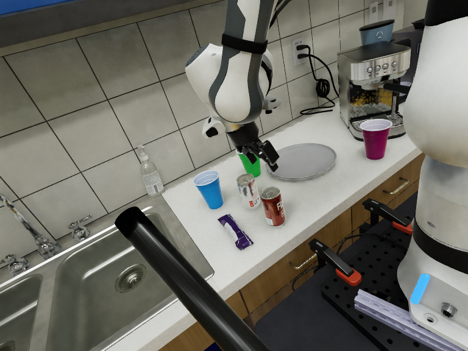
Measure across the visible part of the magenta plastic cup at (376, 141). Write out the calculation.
True size ≈ 13.6 cm
Edge pixels: (376, 118), (376, 159)
Size in the image = 159 − 118 = 41 px
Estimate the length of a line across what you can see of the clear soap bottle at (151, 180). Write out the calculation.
True size ≈ 15.2 cm
Edge pixels: (144, 160), (157, 195)
Size in the image = √((157 − 144)² + (195 − 160)²) = 37 px
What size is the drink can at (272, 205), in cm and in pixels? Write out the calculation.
True size ≈ 11.1 cm
Edge pixels: (268, 187), (277, 226)
Size in the image = √((277 − 268)² + (226 − 187)²) = 40 px
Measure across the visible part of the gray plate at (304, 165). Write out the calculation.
True size ≈ 26.3 cm
Edge pixels: (265, 166), (336, 156)
Size in the image = √((336 − 265)² + (166 − 156)²) = 72 px
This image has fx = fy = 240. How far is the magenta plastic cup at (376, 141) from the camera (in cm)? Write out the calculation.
Distance from the camera = focal length × true size ÷ size in the image = 240 × 13.6 ÷ 41 = 79.6 cm
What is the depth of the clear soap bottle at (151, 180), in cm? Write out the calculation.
Distance from the camera = focal length × true size ÷ size in the image = 240 × 15.2 ÷ 37 = 98.6 cm
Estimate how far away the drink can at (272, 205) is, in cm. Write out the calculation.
Distance from the camera = focal length × true size ÷ size in the image = 240 × 11.1 ÷ 40 = 66.6 cm
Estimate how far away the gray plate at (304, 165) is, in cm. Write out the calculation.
Distance from the camera = focal length × true size ÷ size in the image = 240 × 26.3 ÷ 72 = 87.7 cm
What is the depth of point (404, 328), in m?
0.397
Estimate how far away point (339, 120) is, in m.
1.173
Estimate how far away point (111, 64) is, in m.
0.848
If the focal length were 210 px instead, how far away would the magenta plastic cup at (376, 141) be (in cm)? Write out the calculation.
Distance from the camera = focal length × true size ÷ size in the image = 210 × 13.6 ÷ 41 = 69.7 cm
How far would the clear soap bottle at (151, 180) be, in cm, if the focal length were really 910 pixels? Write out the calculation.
Distance from the camera = focal length × true size ÷ size in the image = 910 × 15.2 ÷ 37 = 373.8 cm
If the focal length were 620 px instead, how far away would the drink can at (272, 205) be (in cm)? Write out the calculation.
Distance from the camera = focal length × true size ÷ size in the image = 620 × 11.1 ÷ 40 = 172.1 cm
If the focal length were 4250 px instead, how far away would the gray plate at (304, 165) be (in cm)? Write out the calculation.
Distance from the camera = focal length × true size ÷ size in the image = 4250 × 26.3 ÷ 72 = 1552.4 cm
